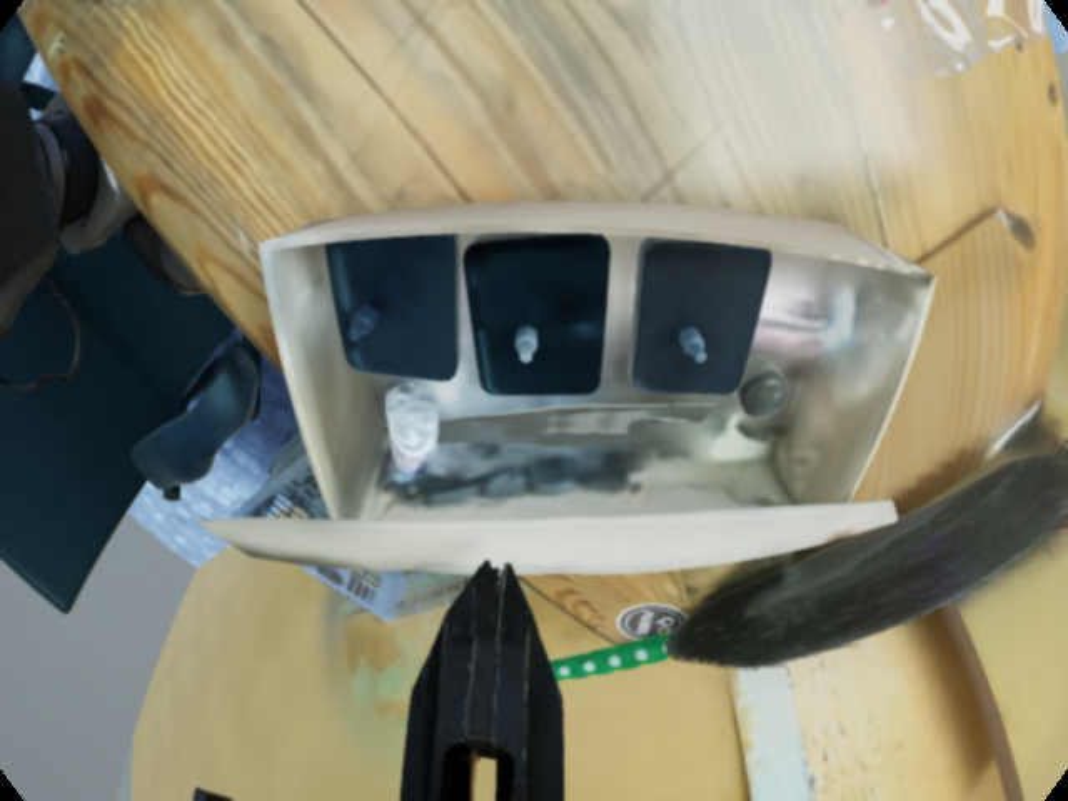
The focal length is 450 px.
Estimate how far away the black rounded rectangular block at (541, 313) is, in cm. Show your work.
Real size ≈ 4.7 cm
Edges: (469, 313), (607, 313)
Apparent size = 607 − 469 = 138 px
Depth = focal length × real size / apparent size = 450 × 4.7 / 138 = 15.3 cm
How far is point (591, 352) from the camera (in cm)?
15.8
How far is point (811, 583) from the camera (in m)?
0.24
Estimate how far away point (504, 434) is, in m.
0.17
